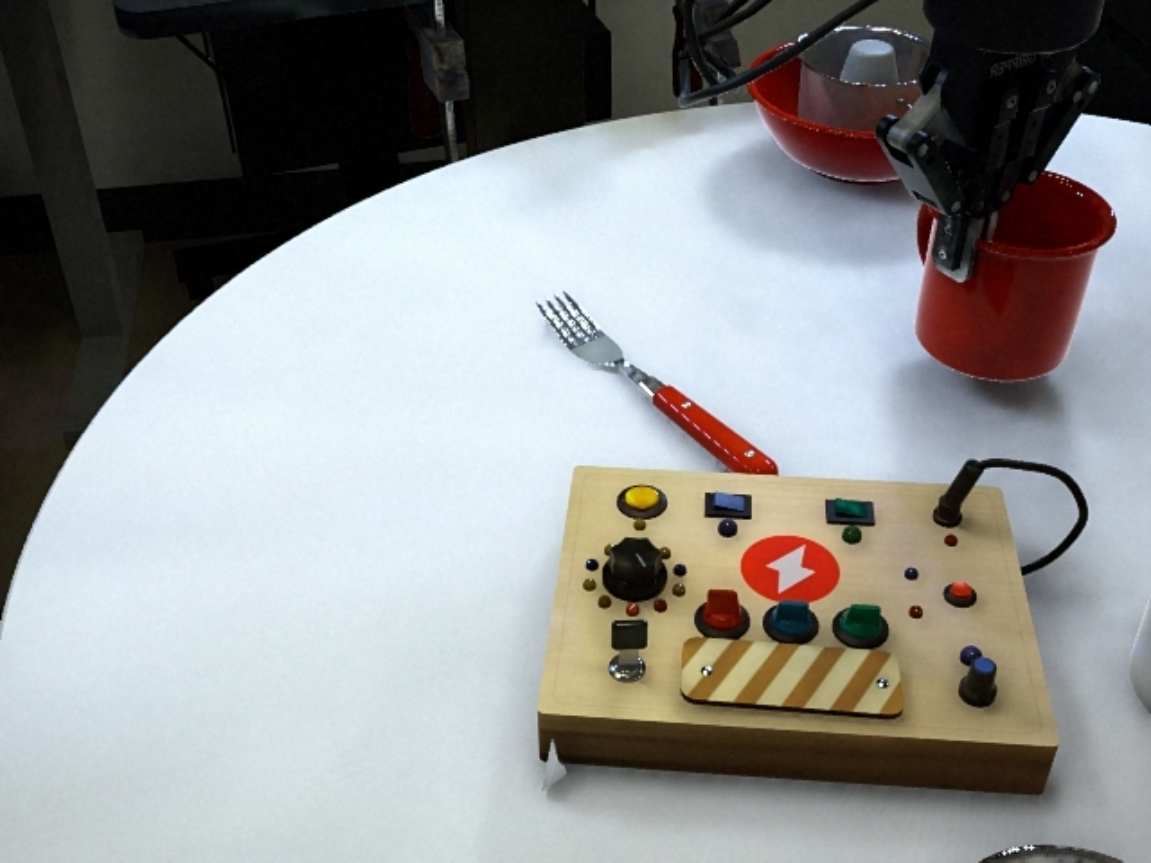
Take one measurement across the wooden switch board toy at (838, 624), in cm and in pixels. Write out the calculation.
Real span: about 19.5 cm
Endpoints: (550, 623), (1033, 626)
Span in pixels = sqrt((1033 - 550)^2 + (626 - 623)^2) = 483 px
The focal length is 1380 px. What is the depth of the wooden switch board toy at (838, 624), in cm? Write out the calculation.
Depth = focal length * real span / span in pixels = 1380 * 19.5 / 483 = 55.7 cm
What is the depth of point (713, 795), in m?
0.53
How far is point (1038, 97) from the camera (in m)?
0.61
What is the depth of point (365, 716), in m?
0.56
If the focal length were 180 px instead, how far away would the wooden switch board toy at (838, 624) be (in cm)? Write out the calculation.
Depth = focal length * real span / span in pixels = 180 * 19.5 / 483 = 7.3 cm
